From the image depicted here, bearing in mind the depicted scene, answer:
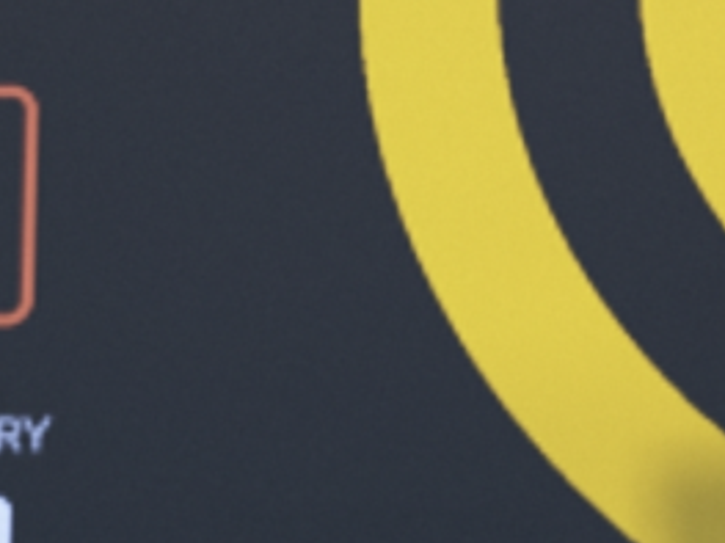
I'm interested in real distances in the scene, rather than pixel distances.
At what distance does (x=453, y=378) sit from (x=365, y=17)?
0.024 metres

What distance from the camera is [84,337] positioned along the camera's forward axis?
146 mm

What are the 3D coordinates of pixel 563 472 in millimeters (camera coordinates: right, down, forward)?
(12, 12, 144)

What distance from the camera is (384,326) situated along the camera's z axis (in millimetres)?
147

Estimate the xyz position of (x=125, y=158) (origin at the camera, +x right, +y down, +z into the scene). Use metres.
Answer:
(-0.014, -0.007, 0.149)

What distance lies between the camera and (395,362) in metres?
0.146

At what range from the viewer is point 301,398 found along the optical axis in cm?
14.5

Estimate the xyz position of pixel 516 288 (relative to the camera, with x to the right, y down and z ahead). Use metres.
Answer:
(0.009, 0.001, 0.147)

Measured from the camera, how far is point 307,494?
14.4cm

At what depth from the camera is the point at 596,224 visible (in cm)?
14.9

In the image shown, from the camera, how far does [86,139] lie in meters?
0.149

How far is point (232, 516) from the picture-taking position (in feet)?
0.470

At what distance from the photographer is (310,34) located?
0.152 m
